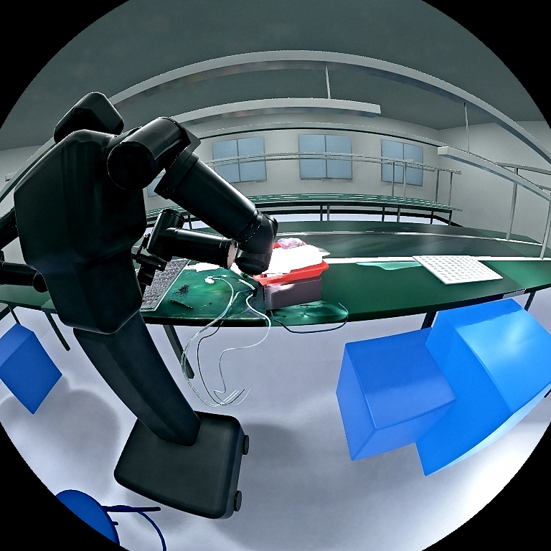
How long would a straight line from the blue box at column 380, row 392 to the dark grey box at column 273, row 299 be?
[A] 50.9 centimetres
[B] 33.5 centimetres
[C] 117.3 centimetres
[D] 77.2 centimetres
[A]

What's the depth to the dark grey box at column 273, row 299?
[A] 60.7 centimetres
[B] 31.0 centimetres
[A]

Which one is more in the foreground, the surface at column 388, row 447 or the surface at column 207, row 253?
[A] the surface at column 207, row 253
[B] the surface at column 388, row 447
[A]

The surface at column 200, row 264 — depth?
[A] 51.9 centimetres
[B] 96.1 centimetres
[B]

How much distance separates the camera from the blue box at column 380, row 392?
[A] 61.5 centimetres
[B] 101.8 centimetres
[A]

Check: the surface at column 104, row 201 nearer than 10 centimetres to camera?
[A] Yes
[B] No
[B]

From this vantage point, how far off is the surface at column 105, row 105?
[A] 6.2 centimetres
[B] 51.8 centimetres
[C] 12.6 centimetres
[D] 25.5 centimetres
[D]

If I'm looking through this camera, how far away is the surface at column 121, row 261?
[A] 76.6 centimetres
[B] 16.4 centimetres
[C] 165.9 centimetres
[D] 35.4 centimetres
[D]

